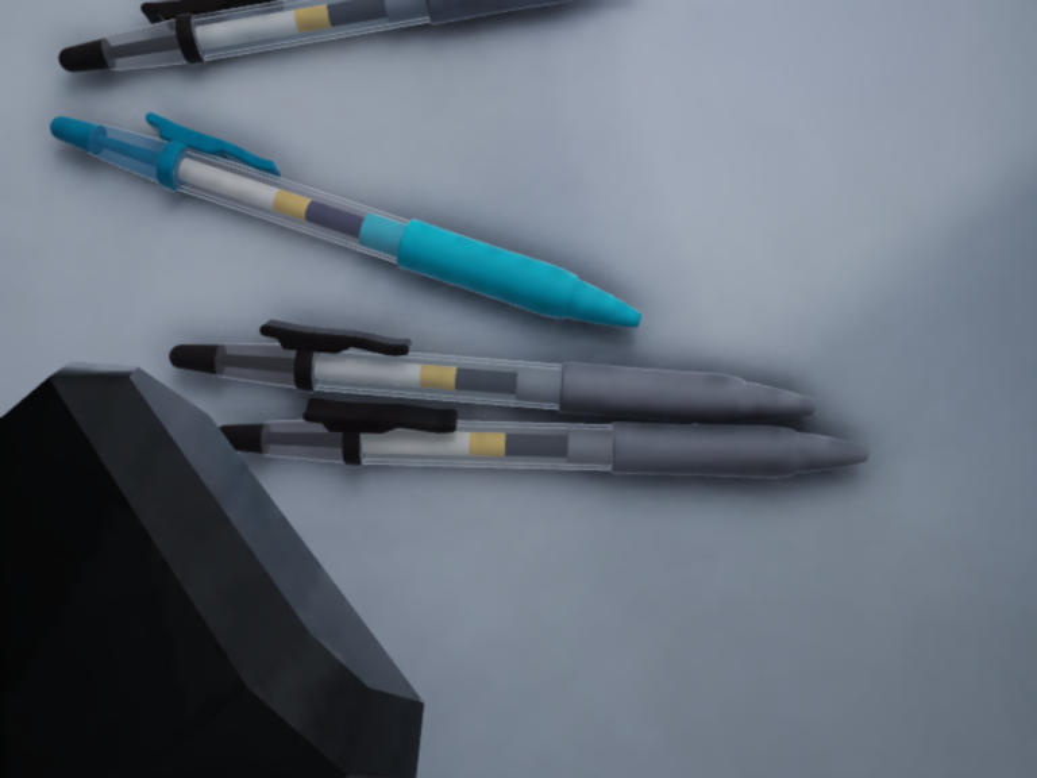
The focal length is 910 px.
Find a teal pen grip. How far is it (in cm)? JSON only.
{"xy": [417, 249], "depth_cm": 20.9}
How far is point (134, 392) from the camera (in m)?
0.102
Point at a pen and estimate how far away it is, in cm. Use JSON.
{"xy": [212, 166], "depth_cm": 21.2}
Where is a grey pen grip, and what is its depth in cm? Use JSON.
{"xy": [709, 443], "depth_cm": 20.1}
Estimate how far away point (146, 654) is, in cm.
8.3
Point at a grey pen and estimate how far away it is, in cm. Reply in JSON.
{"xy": [446, 446], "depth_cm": 20.2}
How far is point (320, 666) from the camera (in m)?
0.085
